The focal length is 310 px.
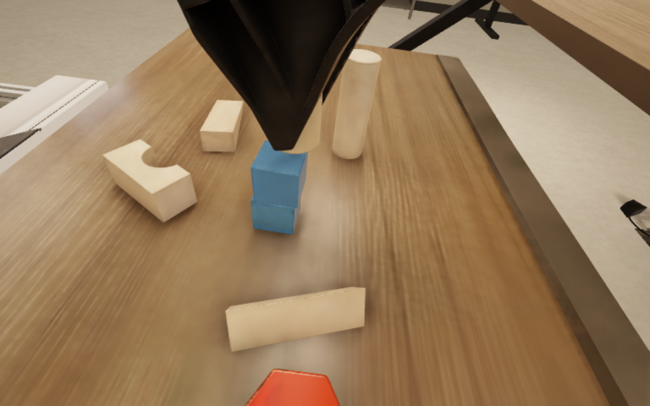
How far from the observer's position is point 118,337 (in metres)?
0.167

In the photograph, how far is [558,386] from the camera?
6.77 inches

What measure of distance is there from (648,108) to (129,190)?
316 millimetres

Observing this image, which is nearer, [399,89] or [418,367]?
[418,367]

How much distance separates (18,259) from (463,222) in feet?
1.013

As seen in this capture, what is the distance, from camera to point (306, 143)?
0.173 meters

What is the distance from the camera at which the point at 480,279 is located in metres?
0.217

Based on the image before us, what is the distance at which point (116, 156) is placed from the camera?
22.6 centimetres

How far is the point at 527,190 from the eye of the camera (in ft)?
0.959

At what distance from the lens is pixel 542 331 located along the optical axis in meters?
0.194

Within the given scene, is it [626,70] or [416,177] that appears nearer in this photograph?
[626,70]

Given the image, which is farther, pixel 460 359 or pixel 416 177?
pixel 416 177

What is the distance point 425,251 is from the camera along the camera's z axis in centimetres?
22.9

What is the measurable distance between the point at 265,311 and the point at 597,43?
0.247 meters

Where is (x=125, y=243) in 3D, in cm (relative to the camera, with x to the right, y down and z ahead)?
(-13.3, 2.7, 20.9)

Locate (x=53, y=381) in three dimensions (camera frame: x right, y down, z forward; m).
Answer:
(-0.130, 0.086, 0.150)

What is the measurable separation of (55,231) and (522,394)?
0.301 metres
